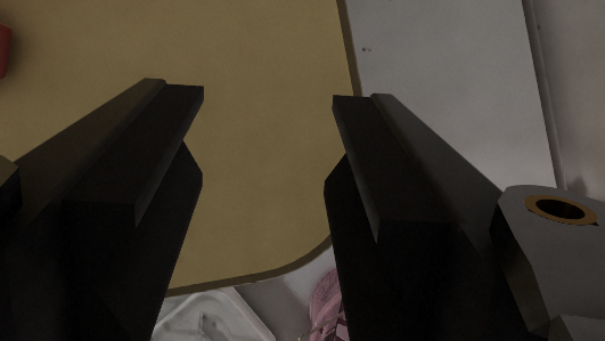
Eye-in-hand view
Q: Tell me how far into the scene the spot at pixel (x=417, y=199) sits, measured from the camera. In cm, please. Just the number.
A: 6.2
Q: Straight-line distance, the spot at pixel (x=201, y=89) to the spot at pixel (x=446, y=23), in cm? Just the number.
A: 40.3
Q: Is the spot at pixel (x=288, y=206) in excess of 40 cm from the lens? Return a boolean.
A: false
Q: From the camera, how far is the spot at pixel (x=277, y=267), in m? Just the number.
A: 0.199
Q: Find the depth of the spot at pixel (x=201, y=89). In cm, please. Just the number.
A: 10.2
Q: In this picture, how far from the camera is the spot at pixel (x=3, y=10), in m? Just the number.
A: 0.193
